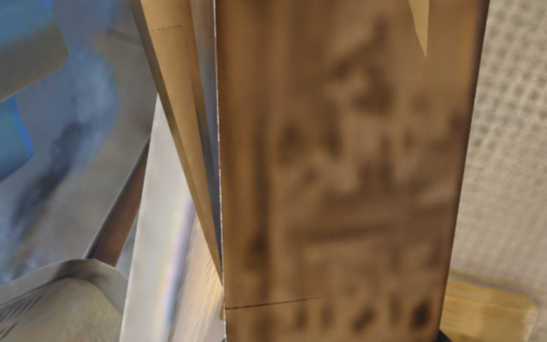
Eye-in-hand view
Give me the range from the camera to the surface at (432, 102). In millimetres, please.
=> 75
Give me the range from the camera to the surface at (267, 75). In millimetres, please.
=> 69
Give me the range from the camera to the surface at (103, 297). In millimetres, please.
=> 521
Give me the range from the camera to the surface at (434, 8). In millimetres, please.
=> 70
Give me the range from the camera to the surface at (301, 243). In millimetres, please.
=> 79
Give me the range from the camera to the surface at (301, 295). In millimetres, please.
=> 82
